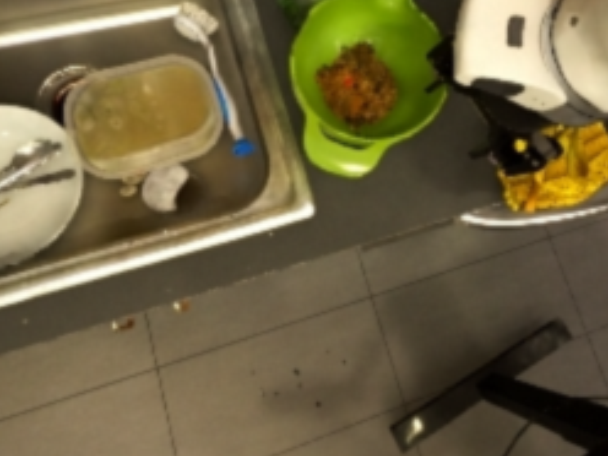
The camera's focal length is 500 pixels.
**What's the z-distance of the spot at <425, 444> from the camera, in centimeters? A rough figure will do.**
143

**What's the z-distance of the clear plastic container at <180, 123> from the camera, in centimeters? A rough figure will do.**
70

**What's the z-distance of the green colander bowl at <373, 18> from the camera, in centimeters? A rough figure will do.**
60

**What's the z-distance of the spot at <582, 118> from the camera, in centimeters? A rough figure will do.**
30

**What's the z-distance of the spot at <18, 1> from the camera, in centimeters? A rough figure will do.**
67

